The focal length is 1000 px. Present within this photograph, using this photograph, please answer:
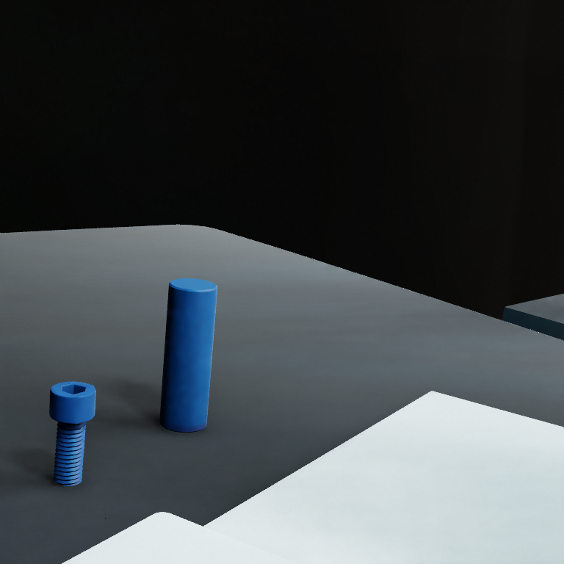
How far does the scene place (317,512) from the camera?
272 millimetres

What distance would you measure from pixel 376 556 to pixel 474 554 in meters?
0.03

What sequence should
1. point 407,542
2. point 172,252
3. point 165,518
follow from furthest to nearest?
point 172,252 → point 407,542 → point 165,518

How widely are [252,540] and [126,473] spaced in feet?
0.20

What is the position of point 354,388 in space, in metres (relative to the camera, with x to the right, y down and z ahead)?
(0.028, 0.042, 0.392)

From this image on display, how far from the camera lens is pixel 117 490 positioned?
28.8 centimetres

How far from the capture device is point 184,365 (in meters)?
0.33

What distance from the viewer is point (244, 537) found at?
25.5cm

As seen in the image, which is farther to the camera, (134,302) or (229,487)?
(134,302)

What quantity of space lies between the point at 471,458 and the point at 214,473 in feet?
0.27

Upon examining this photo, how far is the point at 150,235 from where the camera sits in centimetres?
64.8

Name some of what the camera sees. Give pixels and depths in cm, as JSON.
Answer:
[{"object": "blue peg", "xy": [188, 395], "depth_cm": 33.1}]

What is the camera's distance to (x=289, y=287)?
54.5cm

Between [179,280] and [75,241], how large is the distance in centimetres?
29.3

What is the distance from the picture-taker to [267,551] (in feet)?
0.82

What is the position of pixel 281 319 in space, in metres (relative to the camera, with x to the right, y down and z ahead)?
(0.000, 0.018, 0.480)

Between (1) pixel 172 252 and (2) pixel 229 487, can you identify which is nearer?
(2) pixel 229 487

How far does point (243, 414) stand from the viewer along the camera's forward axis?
35.5 centimetres
